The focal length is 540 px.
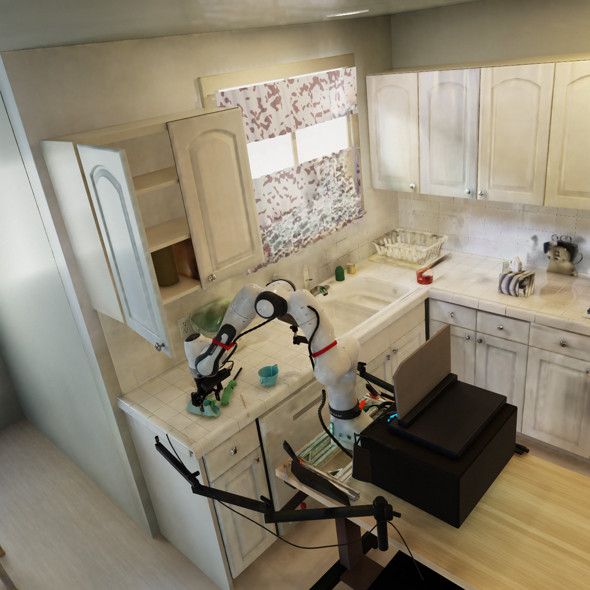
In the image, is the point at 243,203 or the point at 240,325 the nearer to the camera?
the point at 240,325

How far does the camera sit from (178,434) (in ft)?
7.437

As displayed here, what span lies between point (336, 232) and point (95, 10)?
254.6cm

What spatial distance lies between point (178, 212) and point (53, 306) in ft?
2.499

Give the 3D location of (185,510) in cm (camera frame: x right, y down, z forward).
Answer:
(-51.4, 101.6, 254.2)

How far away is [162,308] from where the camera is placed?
1.823 metres

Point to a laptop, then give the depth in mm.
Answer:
(467,410), 1870 mm

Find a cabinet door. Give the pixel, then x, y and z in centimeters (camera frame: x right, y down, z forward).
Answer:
(219, 201), at (-33.3, -41.2, 238.1)

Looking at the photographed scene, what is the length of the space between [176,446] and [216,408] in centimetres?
23.7

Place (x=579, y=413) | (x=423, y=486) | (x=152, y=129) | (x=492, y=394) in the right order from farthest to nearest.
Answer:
(x=579, y=413) → (x=152, y=129) → (x=492, y=394) → (x=423, y=486)

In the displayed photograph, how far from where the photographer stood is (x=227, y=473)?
7.670 ft

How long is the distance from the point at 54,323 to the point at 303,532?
168.4 cm

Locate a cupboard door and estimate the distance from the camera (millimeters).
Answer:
(454, 175), 3198 millimeters

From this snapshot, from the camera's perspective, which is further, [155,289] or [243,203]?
[243,203]

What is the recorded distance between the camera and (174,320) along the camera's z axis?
8.930 feet

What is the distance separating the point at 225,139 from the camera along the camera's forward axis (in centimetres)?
233.7

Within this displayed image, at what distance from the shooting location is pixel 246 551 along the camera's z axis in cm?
254.9

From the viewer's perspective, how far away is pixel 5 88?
79.20 inches

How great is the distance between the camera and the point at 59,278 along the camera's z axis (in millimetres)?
2393

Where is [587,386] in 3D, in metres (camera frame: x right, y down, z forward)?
(1.516, 0.477, 2.795)
